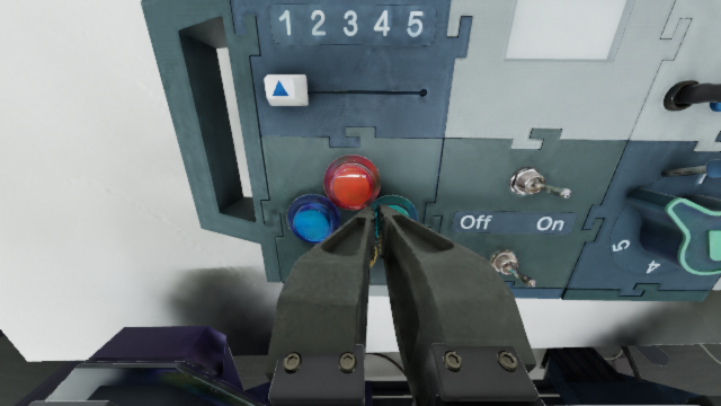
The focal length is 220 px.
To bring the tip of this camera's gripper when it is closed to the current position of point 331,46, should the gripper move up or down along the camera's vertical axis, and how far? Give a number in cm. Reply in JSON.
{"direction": "up", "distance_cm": 8.6}

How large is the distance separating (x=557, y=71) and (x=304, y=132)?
5.13 inches

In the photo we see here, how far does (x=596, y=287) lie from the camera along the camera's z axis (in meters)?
0.157

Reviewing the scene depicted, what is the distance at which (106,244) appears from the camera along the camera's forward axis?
243 millimetres

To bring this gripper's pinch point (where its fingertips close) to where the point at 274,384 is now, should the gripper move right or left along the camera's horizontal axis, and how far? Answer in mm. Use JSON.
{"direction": "left", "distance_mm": 25}

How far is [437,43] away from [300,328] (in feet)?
0.422

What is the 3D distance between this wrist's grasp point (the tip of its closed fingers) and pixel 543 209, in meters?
0.104

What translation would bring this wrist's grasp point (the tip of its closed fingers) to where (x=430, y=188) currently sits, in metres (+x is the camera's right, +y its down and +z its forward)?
(0.033, -0.020, 0.009)

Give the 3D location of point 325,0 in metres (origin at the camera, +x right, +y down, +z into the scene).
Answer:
(-0.016, -0.091, 0.101)

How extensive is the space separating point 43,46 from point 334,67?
25.5cm

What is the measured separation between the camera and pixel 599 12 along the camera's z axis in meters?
0.103

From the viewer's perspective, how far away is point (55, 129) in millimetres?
201

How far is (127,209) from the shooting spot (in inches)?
8.97

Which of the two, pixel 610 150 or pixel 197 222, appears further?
pixel 197 222

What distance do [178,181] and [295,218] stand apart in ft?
0.542

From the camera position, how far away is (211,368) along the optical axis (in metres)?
0.162

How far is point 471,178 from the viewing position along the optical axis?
130 mm

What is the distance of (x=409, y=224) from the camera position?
100 mm

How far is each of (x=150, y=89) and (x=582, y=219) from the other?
335 mm

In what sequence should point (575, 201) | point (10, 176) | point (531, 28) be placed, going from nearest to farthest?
point (531, 28) < point (575, 201) < point (10, 176)

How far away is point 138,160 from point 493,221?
0.304 meters

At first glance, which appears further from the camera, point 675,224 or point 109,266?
point 109,266

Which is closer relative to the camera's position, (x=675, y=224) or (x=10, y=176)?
(x=675, y=224)

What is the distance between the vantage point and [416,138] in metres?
0.123

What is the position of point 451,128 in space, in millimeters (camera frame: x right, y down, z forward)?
(49, -40, 120)

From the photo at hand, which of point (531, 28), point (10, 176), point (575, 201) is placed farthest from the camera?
point (10, 176)

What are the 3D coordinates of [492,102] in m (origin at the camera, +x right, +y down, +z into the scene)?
(0.068, -0.052, 0.116)
